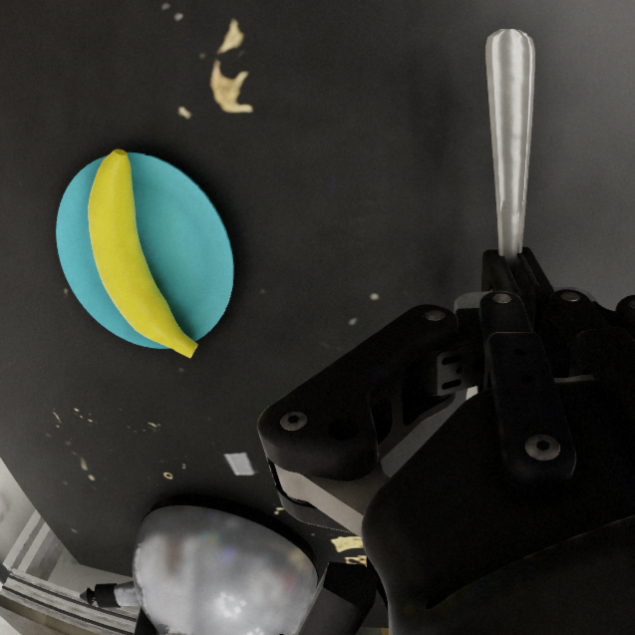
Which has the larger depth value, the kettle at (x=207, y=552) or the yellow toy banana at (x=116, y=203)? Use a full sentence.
Of the kettle at (x=207, y=552) and the yellow toy banana at (x=116, y=203), the camera is farther from the kettle.
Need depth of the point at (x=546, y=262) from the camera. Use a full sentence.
The point at (x=546, y=262) is at a depth of 192 millimeters.
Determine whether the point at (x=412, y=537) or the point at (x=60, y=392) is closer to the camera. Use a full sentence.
The nearer to the camera, of the point at (x=412, y=537) and the point at (x=60, y=392), is the point at (x=412, y=537).
